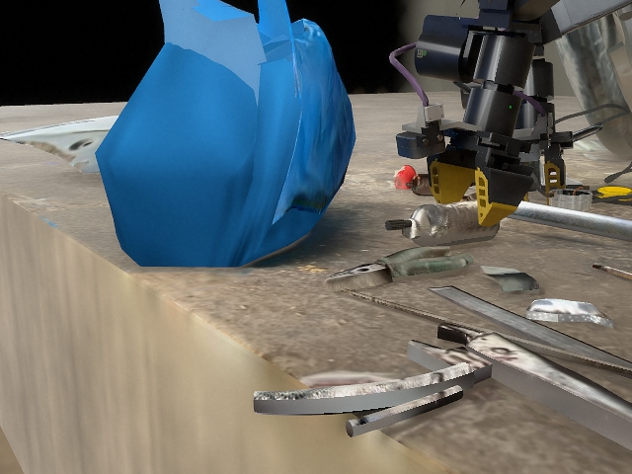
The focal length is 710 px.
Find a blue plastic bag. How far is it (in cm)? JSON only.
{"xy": [210, 124], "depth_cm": 69.5}
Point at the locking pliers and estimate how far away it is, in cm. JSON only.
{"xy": [581, 395], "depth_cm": 39.8}
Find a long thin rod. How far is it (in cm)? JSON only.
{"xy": [617, 367], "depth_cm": 46.4}
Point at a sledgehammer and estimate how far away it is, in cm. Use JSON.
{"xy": [579, 220], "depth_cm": 82.5}
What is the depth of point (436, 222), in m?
0.765
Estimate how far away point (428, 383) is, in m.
0.423
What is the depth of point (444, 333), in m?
0.522
